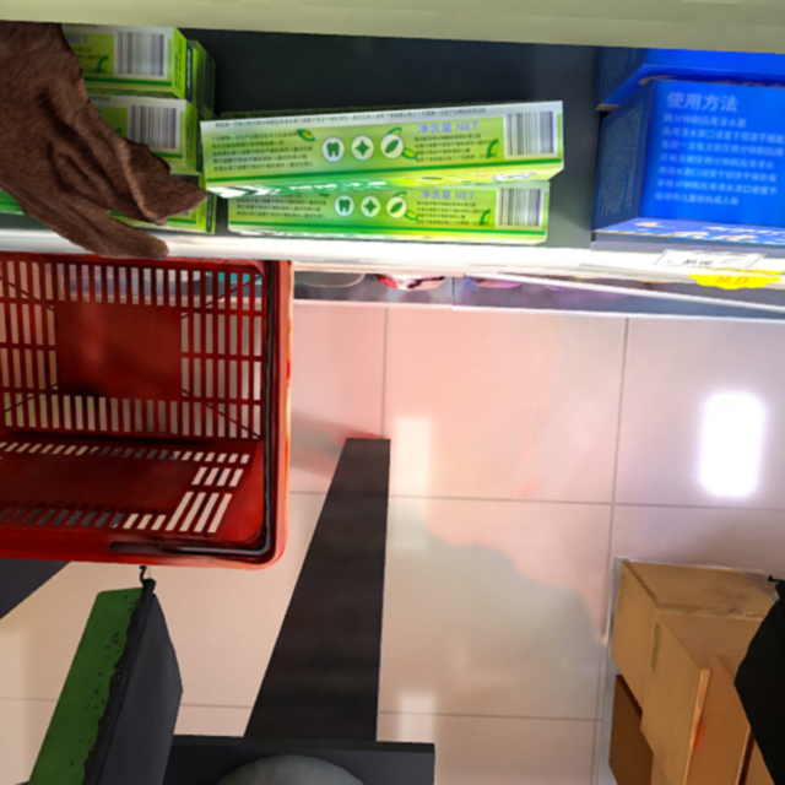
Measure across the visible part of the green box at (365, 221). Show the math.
Physical size ≈ 18.7 cm
Edges: (229, 229), (548, 211)
Size in pixels = sqrt((548 - 229)^2 + (229 - 211)^2) = 320 px
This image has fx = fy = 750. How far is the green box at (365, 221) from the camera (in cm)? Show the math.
Distance = focal length * physical size / size in pixels = 750 * 18.7 / 320 = 43.8 cm
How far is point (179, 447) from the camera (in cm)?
94.9
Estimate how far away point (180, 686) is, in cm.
11.6
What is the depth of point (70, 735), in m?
0.086
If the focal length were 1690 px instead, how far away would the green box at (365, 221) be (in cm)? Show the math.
Distance = focal length * physical size / size in pixels = 1690 * 18.7 / 320 = 98.8 cm
